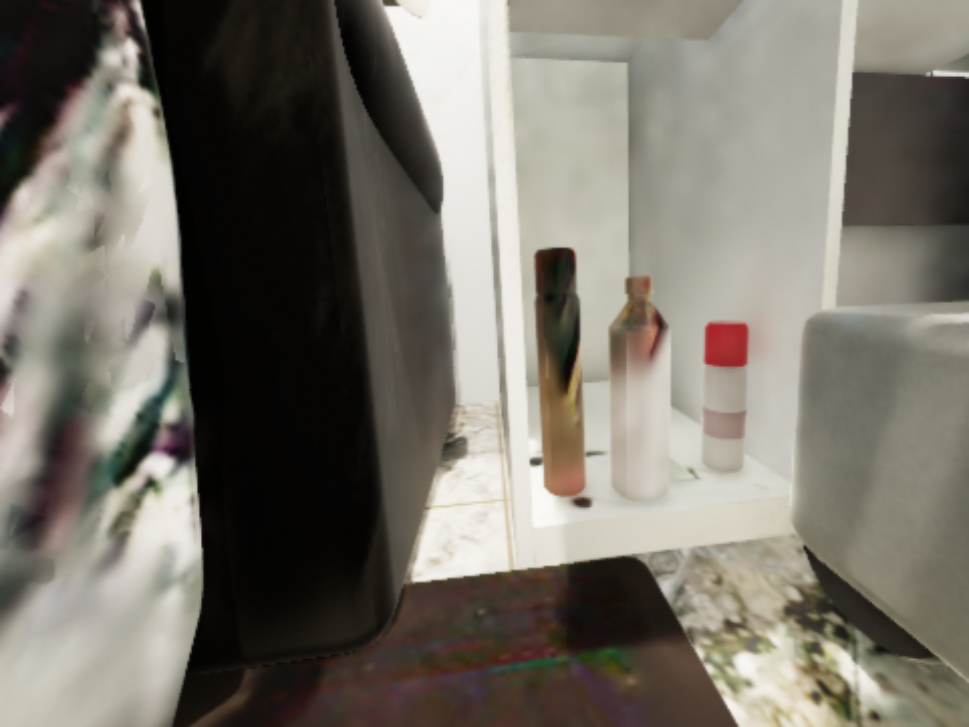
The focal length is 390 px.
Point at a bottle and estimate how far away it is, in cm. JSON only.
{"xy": [645, 393], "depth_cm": 41.4}
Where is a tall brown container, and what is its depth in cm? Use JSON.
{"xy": [548, 311], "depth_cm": 42.2}
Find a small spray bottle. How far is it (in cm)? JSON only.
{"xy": [726, 403], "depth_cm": 48.1}
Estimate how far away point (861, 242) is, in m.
1.071
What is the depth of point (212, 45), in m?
0.232
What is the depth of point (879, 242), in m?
1.078
